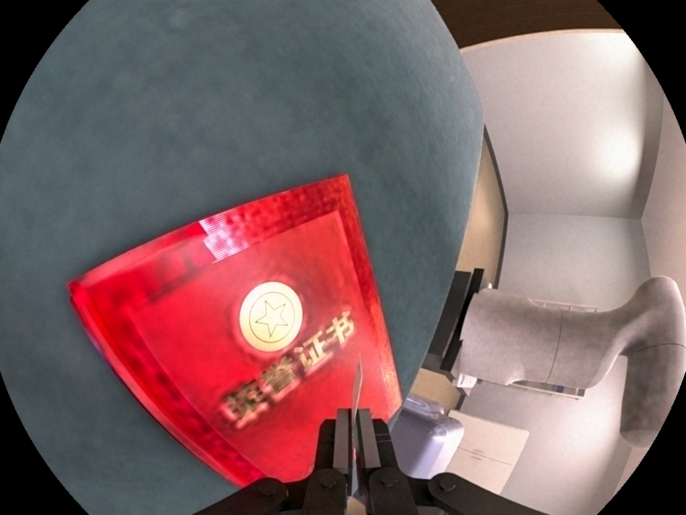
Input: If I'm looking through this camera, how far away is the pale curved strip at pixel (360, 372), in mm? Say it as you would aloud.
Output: ninety-one millimetres
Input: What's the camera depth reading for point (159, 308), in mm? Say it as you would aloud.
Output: seventy-six millimetres
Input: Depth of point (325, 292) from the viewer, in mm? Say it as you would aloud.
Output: one hundred thirty-four millimetres
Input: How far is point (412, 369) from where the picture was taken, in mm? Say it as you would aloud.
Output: two hundred thirty-four millimetres
